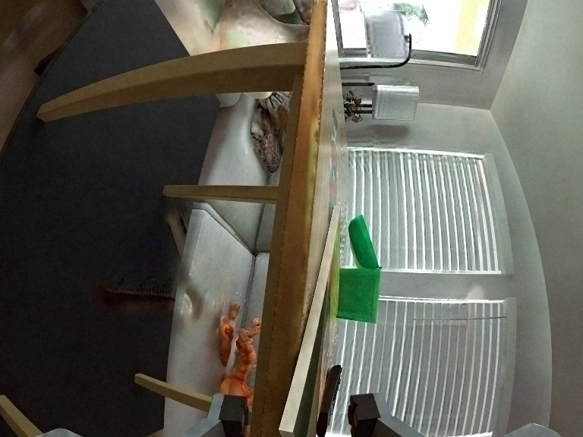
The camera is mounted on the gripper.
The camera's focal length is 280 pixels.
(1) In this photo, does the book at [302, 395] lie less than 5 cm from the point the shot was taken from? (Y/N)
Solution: N.
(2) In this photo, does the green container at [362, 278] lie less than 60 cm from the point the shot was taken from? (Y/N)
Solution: Y.
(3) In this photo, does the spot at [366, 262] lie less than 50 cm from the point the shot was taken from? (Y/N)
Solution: Y.
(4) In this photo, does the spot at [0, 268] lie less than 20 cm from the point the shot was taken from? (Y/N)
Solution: N.
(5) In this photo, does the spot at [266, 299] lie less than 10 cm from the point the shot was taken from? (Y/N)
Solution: N.
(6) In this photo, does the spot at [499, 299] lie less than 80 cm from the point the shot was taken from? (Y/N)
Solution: N.
